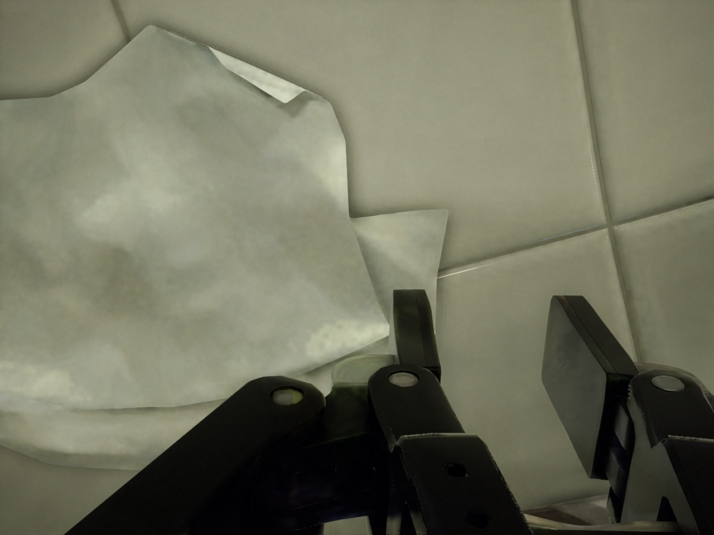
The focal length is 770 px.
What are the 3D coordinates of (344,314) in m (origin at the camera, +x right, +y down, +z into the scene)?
(-0.004, 0.013, 0.219)

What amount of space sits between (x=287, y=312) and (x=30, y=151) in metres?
0.079

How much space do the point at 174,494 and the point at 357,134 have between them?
131mm

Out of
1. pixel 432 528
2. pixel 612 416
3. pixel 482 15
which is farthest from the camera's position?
pixel 482 15

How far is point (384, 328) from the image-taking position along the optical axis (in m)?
0.219

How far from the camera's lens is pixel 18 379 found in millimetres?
213

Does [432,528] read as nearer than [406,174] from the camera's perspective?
Yes

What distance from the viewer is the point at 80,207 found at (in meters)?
0.202

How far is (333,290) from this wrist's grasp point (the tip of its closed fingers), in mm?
59

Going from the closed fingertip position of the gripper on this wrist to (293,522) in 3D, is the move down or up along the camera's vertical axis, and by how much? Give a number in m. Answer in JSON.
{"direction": "down", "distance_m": 0.025}

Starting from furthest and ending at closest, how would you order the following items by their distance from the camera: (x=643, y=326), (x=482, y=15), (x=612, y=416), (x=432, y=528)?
(x=643, y=326)
(x=482, y=15)
(x=612, y=416)
(x=432, y=528)

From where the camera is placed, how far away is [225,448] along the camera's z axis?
104mm

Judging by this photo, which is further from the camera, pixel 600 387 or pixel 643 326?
pixel 643 326

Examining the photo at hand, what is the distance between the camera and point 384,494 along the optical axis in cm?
12.3

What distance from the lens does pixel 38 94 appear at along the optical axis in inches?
7.91

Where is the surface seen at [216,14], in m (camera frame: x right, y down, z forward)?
(-0.036, -0.064, 0.195)

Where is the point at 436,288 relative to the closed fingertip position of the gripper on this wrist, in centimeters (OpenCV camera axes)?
(-0.5, -0.8, 5.5)

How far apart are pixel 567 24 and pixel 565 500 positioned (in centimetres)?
15.1

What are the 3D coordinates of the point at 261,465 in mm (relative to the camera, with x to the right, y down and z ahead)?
(-13, 27, 106)

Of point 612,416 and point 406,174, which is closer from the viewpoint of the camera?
point 612,416

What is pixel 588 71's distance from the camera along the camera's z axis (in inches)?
8.03

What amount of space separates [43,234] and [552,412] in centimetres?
15.9

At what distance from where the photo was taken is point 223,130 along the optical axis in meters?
0.199

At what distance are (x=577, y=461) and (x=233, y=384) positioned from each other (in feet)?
0.373

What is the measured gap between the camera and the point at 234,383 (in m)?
0.219

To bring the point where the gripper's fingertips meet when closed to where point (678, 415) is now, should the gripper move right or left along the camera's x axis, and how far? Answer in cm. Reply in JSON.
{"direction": "right", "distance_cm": 2.0}

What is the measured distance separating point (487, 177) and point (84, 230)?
0.109 meters
